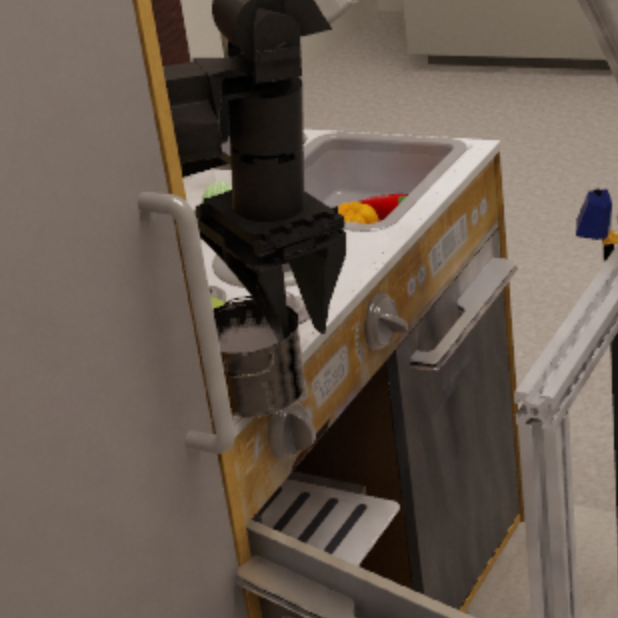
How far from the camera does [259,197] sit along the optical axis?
1124 millimetres

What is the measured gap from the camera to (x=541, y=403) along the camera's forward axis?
43.04 inches

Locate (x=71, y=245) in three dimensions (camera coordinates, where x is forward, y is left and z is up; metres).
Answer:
(0.945, 0.156, 0.042)

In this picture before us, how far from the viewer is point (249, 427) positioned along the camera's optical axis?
1.19 metres

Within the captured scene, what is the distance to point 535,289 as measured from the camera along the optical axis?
2349mm

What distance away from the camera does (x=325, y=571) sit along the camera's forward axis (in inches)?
45.54

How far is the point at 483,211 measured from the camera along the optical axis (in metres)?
1.59

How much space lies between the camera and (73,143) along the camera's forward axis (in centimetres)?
93.4

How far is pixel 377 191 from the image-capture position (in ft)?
5.47

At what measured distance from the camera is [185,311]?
3.543 feet
